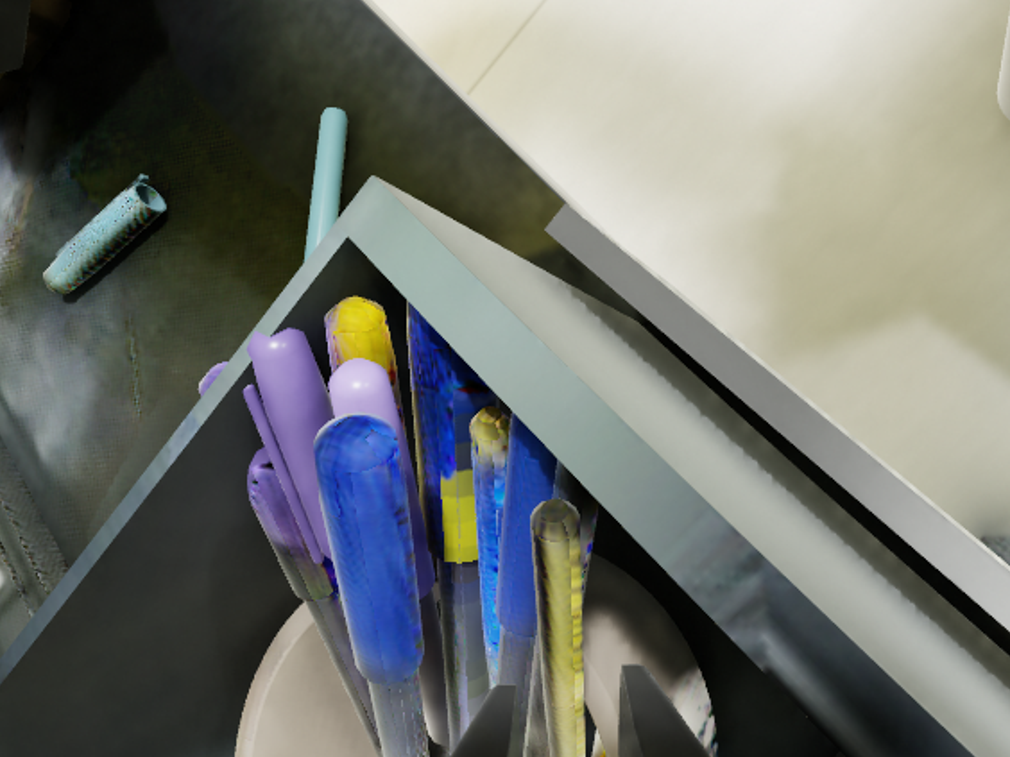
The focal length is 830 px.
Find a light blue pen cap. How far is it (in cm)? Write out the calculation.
Position in the image: (94, 235)
Edge pixels: (49, 287), (155, 189)
Apparent size = √((155 − 49)² + (287 − 189)²) = 144 px
Actual size ≈ 4.9 cm
Distance = focal length × actual size / apparent size = 830 × 4.9 / 144 = 28.2 cm
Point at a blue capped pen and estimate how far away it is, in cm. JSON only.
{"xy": [373, 557], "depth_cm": 10.1}
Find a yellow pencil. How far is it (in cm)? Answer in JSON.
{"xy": [564, 663], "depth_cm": 11.8}
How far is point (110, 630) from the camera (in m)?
0.131
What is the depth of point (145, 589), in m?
0.130
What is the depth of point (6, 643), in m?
0.253
